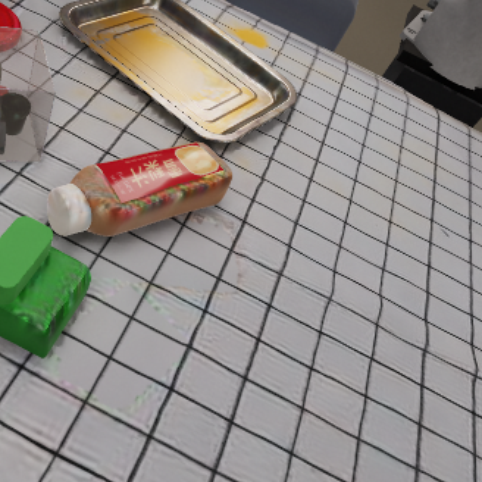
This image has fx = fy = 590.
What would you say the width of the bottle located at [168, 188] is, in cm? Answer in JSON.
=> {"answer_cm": 5.9}
